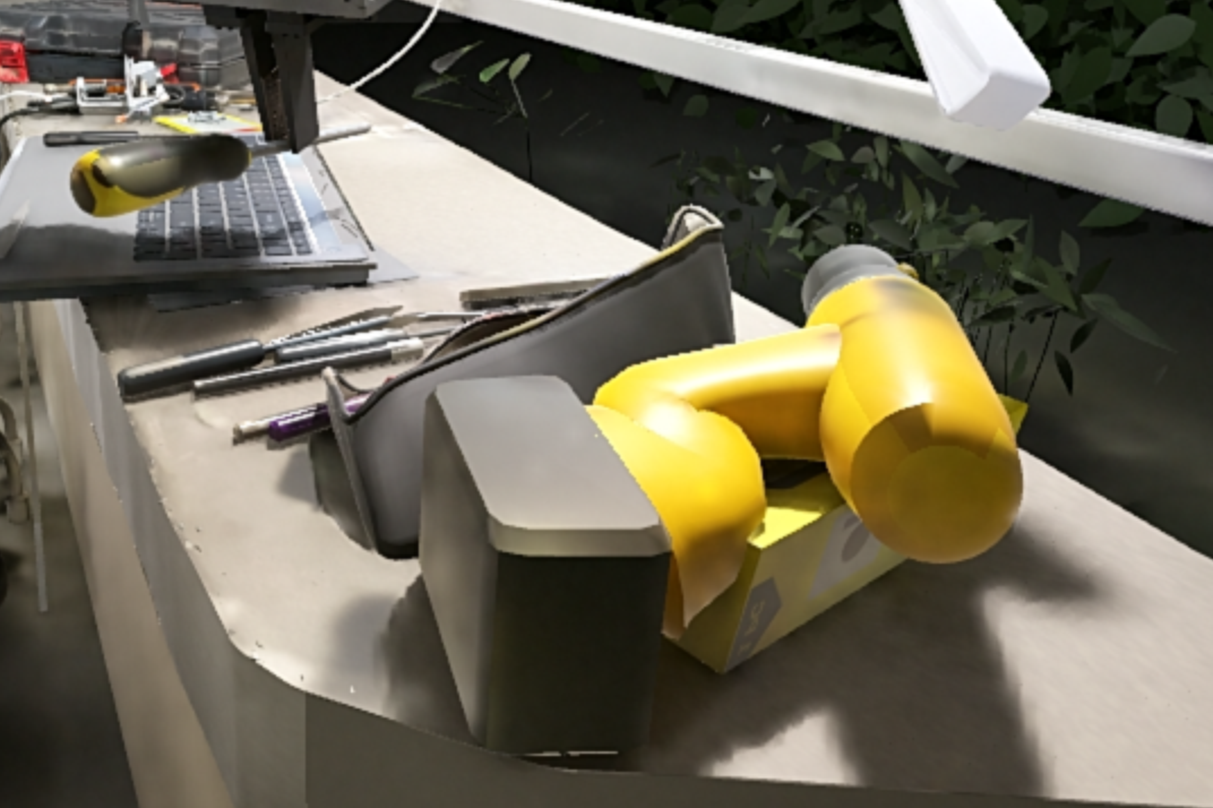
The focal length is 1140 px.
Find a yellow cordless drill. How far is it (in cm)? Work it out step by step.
Position in the image: (883, 367)
Endpoints: (432, 602), (1002, 406)
Apparent span = sqrt((1002 - 432)^2 + (602 - 406)^2) = 603 px
Physical span: about 17.2 cm
Depth = focal length * physical span / apparent span = 1140 * 17.2 / 603 = 32.5 cm
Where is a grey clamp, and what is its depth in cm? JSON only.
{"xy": [105, 107], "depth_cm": 109.1}
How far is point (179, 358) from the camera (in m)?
0.531
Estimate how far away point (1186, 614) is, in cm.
39.4
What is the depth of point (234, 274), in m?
0.652
